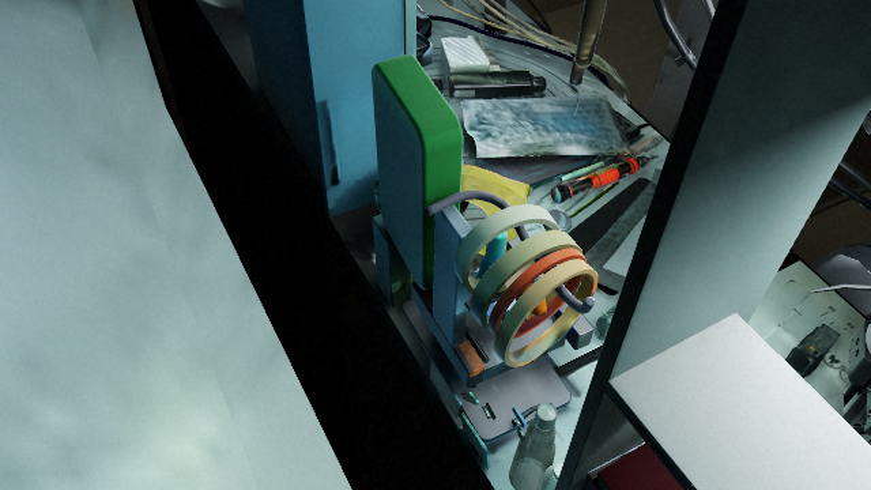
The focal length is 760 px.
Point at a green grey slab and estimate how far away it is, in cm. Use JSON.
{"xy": [413, 131], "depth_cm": 45.4}
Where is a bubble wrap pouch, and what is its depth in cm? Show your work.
Pixel: (594, 135)
Edge pixels: (465, 127), (620, 124)
Apparent size = sqrt((620 - 465)^2 + (127 - 124)^2) = 155 px
True size: about 16.4 cm
Depth = focal length * true size / apparent size = 760 * 16.4 / 155 = 80.4 cm
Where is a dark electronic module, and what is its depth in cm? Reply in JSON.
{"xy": [807, 360], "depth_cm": 63.0}
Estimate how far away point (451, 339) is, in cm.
54.9
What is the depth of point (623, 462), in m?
0.408
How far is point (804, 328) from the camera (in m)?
0.657
